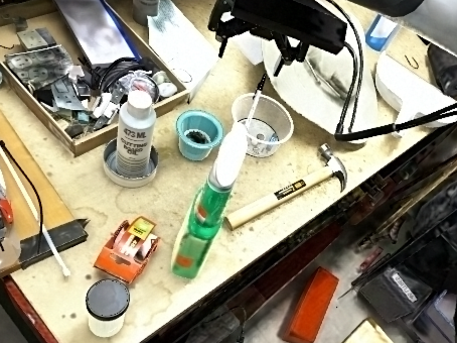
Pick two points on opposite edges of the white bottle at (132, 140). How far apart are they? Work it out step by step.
Real span ~ 5.1 cm
Opposite edges: (116, 139), (151, 142)
Span in pixels = sqrt((151 - 116)**2 + (142 - 139)**2) = 35 px
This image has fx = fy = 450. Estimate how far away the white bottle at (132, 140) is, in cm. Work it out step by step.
Depth = focal length * real span / span in pixels = 450 * 5.1 / 35 = 65.6 cm
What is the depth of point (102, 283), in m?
0.562
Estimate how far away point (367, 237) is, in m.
2.007
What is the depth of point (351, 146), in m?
0.991
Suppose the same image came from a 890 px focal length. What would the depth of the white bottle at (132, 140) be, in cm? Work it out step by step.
Depth = focal length * real span / span in pixels = 890 * 5.1 / 35 = 129.7 cm
